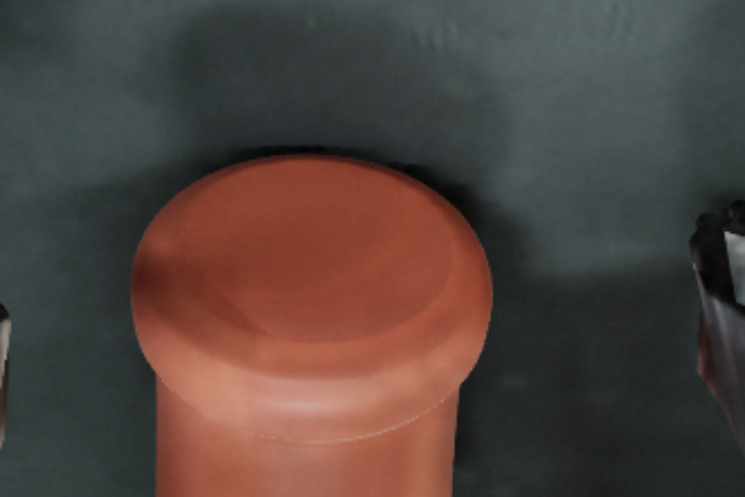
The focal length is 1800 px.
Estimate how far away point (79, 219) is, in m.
0.17
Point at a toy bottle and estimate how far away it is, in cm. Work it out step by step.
Position in the image: (302, 291)
Opposite edges: (155, 386), (459, 386)
Span in pixels = 459 - 155 = 304 px
Actual span ≈ 2.5 cm
Distance = focal length * actual span / span in pixels = 1800 * 2.5 / 304 = 14.8 cm
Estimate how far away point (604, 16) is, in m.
0.14
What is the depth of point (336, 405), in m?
0.14
